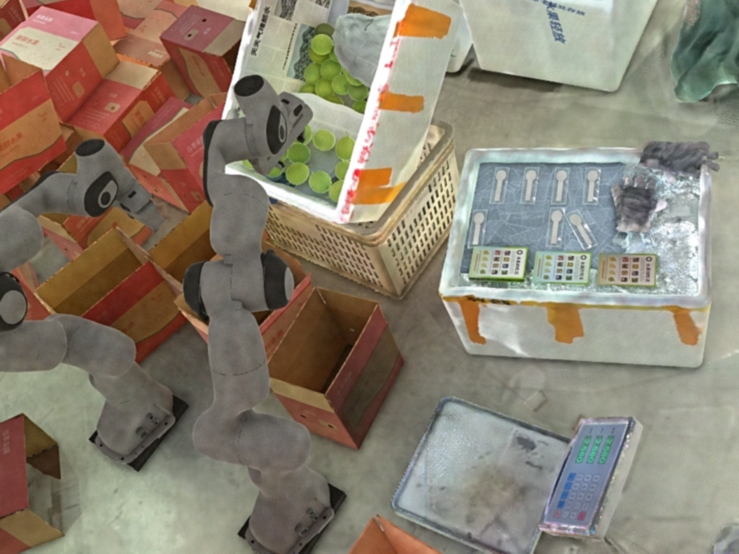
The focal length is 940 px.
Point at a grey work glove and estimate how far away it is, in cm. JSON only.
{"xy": [636, 196], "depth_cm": 217.3}
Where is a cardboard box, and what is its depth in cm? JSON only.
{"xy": [344, 379], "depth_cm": 210.3}
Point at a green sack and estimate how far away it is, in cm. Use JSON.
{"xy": [721, 42], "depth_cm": 252.4}
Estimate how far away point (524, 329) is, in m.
2.19
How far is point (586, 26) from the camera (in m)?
2.60
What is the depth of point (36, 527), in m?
2.22
